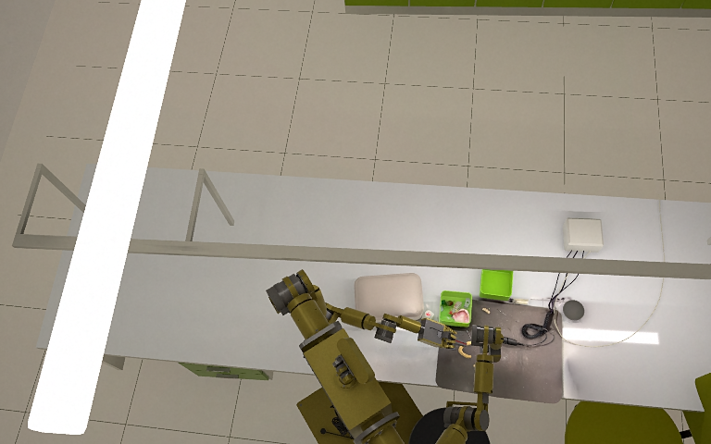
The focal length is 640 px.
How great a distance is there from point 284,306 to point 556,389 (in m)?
1.17

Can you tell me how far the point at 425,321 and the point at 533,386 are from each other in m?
0.53

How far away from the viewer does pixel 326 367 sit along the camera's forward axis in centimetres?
213.0

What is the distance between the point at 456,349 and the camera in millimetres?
2694

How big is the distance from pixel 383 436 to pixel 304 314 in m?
0.49

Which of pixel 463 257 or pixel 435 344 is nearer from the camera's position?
pixel 463 257

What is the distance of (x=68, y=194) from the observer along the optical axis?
110.84 inches

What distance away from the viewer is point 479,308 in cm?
275.9

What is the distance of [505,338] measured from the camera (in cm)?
267.2

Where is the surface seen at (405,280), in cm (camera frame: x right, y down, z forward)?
(21.3, 24.8, 270.0)

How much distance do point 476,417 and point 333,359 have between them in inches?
21.10

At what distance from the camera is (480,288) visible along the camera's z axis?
2727 mm

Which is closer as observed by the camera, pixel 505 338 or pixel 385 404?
pixel 385 404

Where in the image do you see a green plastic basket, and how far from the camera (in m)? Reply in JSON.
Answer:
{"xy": [452, 294], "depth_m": 2.760}

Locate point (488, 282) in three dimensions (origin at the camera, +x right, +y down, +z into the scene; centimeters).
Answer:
(58.3, 26.6, 280.2)

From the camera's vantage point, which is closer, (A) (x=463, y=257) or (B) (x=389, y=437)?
(B) (x=389, y=437)

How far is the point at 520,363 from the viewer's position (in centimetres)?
265.2

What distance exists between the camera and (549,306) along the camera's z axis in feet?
8.95
